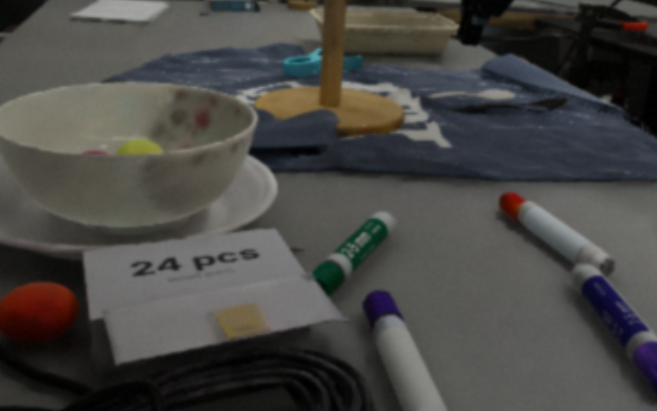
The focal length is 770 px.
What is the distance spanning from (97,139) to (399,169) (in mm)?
253

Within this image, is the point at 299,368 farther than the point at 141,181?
No

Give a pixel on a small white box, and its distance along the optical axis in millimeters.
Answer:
(125, 311), 376 millimeters

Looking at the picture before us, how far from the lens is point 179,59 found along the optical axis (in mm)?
1018

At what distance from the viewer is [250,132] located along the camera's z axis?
20.42 inches

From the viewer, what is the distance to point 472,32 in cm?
87.6

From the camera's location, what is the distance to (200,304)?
387mm

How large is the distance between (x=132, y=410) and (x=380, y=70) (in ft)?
2.513

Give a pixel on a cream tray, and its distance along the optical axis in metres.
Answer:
(359, 35), 1.134 metres

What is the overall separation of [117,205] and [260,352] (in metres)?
0.152

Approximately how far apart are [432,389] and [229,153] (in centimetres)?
21.7

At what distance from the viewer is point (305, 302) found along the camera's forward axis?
1.308 ft

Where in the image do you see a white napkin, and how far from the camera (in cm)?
(123, 11), 138.6 cm

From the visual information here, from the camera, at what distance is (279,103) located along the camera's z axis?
0.823 m

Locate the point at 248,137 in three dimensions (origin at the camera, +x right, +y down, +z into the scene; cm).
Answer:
(-5.4, -4.6, 51.9)

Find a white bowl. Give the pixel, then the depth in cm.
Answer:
(47,120), 57.7 cm

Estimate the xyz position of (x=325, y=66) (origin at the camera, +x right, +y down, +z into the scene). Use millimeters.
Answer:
(-4, -146, 804)

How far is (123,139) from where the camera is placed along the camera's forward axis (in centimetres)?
61.3

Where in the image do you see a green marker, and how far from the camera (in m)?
(354, 254), 0.490 m

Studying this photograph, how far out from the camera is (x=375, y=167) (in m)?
0.670

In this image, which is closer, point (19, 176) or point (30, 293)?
point (30, 293)

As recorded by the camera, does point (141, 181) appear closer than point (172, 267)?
No
